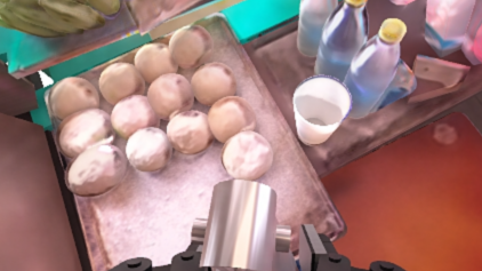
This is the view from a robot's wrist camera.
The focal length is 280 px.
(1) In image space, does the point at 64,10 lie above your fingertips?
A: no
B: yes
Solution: B
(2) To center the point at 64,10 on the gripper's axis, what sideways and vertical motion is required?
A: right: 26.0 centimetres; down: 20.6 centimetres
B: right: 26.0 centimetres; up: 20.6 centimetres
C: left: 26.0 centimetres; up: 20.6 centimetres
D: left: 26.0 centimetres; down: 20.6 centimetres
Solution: C
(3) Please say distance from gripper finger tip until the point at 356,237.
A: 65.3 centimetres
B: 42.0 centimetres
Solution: B
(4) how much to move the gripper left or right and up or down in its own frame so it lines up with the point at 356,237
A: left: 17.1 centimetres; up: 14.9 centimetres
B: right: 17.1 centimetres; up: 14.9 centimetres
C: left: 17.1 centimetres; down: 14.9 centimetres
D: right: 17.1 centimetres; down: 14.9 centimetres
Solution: D
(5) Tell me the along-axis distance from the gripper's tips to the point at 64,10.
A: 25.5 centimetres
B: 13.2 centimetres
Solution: A
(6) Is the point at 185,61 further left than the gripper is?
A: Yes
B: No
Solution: A
